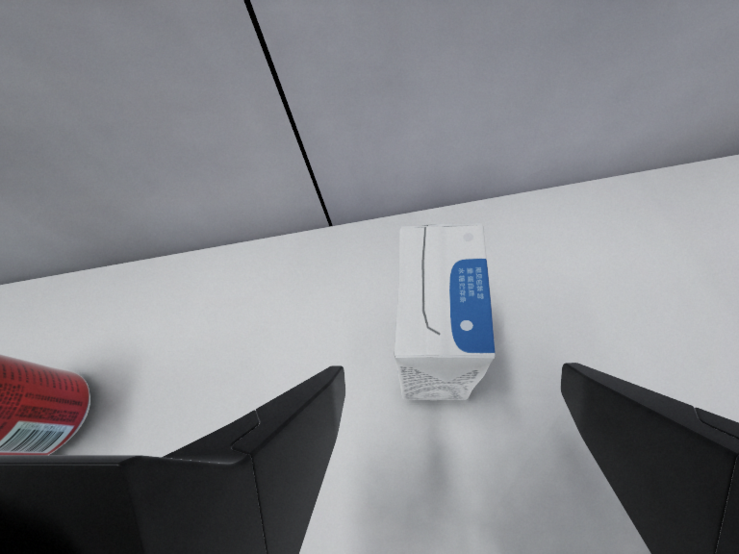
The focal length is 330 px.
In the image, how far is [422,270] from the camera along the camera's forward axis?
143 millimetres

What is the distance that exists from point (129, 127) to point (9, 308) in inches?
8.41

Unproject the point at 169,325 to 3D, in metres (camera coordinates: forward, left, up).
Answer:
(0.272, 0.150, -0.038)

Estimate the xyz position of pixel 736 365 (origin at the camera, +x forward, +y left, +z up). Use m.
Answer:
(0.193, -0.238, -0.058)

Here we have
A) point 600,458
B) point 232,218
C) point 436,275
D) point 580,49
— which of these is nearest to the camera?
point 600,458

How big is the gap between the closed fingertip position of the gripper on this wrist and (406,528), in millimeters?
134

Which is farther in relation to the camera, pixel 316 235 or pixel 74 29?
pixel 316 235

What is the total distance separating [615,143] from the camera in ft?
0.821

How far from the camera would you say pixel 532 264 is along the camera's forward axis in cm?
24.9

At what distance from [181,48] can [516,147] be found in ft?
0.710

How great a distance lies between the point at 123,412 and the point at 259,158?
0.196 metres

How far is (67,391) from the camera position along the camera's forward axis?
23.3cm

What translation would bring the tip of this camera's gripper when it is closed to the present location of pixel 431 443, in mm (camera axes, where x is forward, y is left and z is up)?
(98, -13, -70)

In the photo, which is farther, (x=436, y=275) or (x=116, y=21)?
(x=116, y=21)

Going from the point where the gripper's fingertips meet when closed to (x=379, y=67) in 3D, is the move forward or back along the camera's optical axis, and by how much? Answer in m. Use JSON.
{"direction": "forward", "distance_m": 0.082}

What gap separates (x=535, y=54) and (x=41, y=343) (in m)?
0.402

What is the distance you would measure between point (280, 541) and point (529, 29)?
24.0 cm

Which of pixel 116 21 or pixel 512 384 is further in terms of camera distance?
pixel 512 384

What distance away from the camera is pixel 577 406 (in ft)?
0.292

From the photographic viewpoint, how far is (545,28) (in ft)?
0.572

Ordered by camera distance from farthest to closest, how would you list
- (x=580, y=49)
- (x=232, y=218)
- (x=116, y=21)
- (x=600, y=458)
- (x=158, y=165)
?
1. (x=232, y=218)
2. (x=158, y=165)
3. (x=580, y=49)
4. (x=116, y=21)
5. (x=600, y=458)

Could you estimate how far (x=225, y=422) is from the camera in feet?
0.753

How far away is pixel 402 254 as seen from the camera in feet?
0.484

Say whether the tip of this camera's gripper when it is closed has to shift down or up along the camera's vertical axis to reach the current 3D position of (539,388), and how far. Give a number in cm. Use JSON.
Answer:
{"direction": "down", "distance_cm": 3.9}

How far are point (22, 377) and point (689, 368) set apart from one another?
0.404 metres

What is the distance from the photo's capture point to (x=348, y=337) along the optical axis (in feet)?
0.802

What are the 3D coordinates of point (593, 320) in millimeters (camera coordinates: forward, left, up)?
(221, -159, -31)
